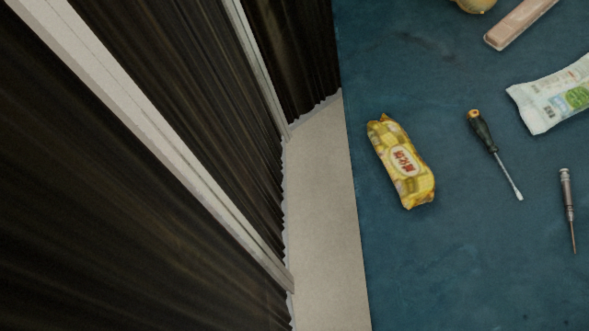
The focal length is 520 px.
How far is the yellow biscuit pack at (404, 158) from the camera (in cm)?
99.5
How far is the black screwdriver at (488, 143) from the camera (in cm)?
100.0
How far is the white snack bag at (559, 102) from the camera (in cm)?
105.1
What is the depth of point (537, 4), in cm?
111.5
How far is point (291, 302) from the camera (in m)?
1.640
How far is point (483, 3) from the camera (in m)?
1.115
